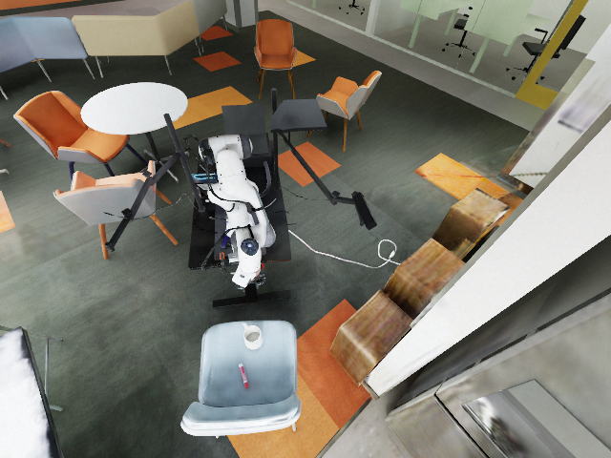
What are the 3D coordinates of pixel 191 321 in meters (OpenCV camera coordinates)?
(-0.871, 0.703, 2.240)

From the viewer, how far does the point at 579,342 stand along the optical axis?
64.4 cm

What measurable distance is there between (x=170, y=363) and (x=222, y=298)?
1.864ft

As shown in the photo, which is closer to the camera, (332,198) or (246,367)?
(332,198)

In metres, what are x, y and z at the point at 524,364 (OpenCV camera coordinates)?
(0.590, 0.366, 0.790)

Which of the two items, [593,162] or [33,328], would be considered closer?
[593,162]

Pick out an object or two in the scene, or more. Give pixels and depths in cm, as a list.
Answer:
- white mug (255,343): 149.6 cm
- wooden stool (470,221): 243.3 cm
- round table (147,126): 253.7 cm
- blue grey chair (279,394): 143.4 cm

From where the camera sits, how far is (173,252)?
261.7 centimetres

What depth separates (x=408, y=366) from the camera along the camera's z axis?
1427 mm

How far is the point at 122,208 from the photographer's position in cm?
215.8

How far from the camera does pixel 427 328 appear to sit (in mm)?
1161

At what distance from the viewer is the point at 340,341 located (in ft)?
6.36

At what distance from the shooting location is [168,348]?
2105 millimetres

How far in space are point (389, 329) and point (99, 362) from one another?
1983 millimetres

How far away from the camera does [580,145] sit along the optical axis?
1.927 ft

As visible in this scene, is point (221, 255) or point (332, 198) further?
point (221, 255)

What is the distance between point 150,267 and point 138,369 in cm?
82.7

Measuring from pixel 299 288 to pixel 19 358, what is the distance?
5.568ft
